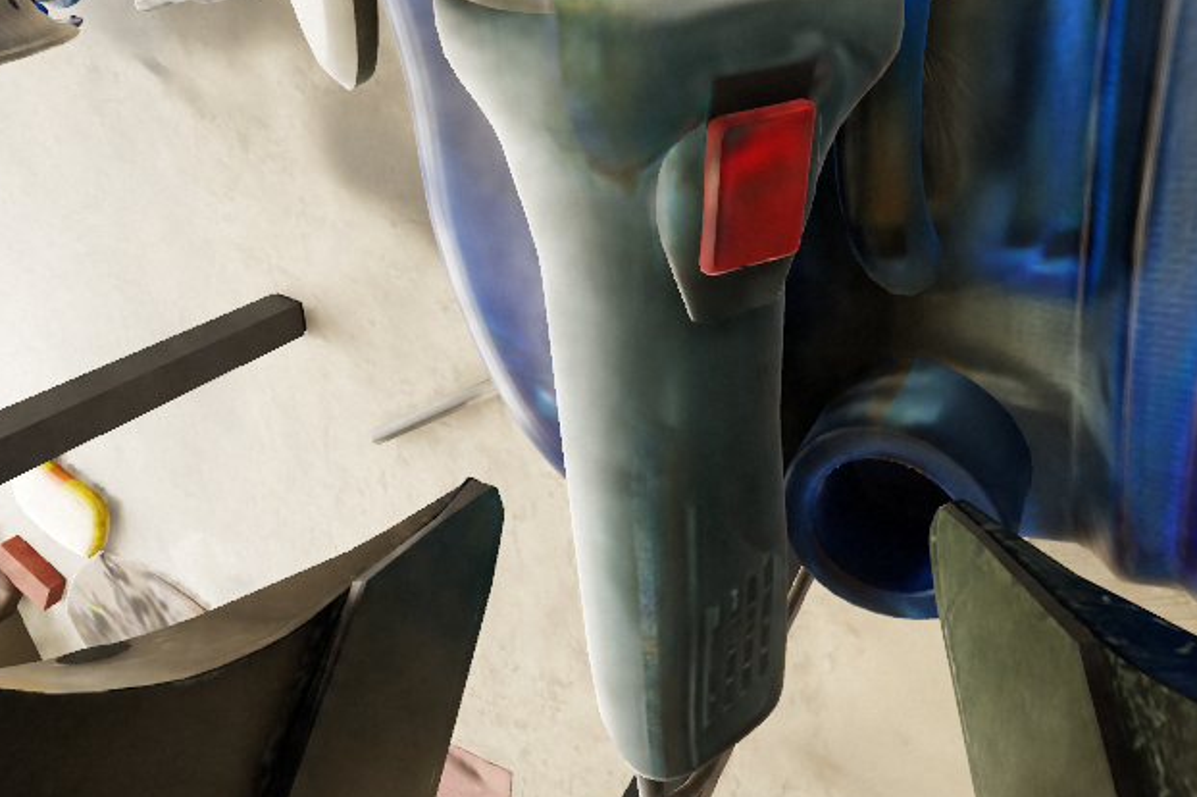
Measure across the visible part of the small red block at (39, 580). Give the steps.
True size ≈ 15.9 cm
Opposite edges: (0, 544), (61, 600)
Apparent size = √((61 − 0)² + (600 − 544)²) = 83 px
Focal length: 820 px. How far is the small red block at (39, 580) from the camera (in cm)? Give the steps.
Depth = focal length × true size ÷ apparent size = 820 × 15.9 ÷ 83 = 157.1 cm
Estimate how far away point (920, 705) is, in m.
0.839
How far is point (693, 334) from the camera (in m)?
0.153
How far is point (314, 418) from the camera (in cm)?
104.4
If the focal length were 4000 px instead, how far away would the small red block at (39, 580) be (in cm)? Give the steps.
Depth = focal length × true size ÷ apparent size = 4000 × 15.9 ÷ 83 = 766.3 cm
